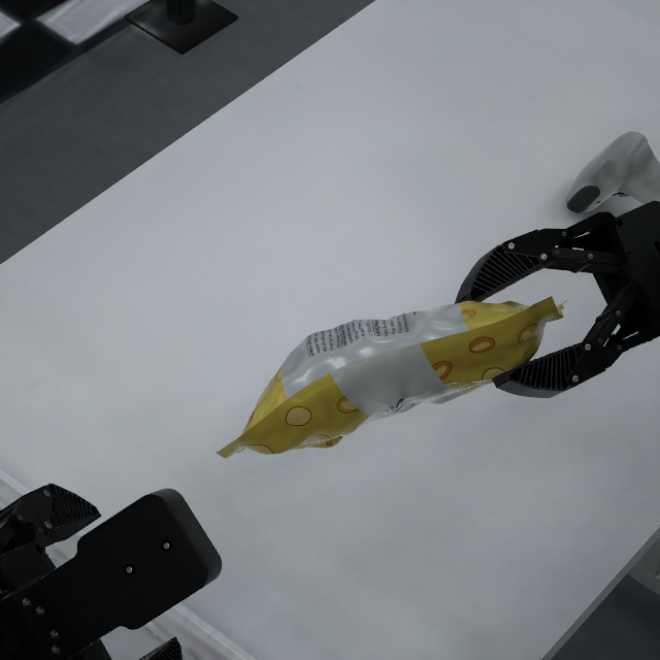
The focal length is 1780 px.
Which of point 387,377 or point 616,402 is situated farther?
point 616,402

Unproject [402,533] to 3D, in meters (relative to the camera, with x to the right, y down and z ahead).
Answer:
(0.058, 0.161, 1.412)

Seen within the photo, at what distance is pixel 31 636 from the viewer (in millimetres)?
766

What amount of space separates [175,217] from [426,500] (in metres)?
0.386

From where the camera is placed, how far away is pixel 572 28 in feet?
6.106

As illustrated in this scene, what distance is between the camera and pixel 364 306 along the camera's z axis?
1.577 metres

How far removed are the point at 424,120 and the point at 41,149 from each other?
3.926ft

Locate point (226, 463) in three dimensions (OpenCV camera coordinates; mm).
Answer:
(-84, 109, 1451)

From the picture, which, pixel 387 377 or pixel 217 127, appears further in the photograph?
pixel 217 127

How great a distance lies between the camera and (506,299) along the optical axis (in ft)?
5.221

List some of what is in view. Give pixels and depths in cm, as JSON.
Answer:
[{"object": "light grey barcode scanner", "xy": [640, 165], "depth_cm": 161.4}, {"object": "yellow silver snack bag", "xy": [386, 360], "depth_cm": 114.1}]

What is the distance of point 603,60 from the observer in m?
1.828

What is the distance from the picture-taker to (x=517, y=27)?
1858mm

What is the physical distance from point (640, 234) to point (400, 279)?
0.386 m

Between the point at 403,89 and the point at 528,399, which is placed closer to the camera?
the point at 528,399

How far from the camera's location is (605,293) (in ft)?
4.216

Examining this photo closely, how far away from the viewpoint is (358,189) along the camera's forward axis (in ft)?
5.510

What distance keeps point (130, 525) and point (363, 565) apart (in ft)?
2.074
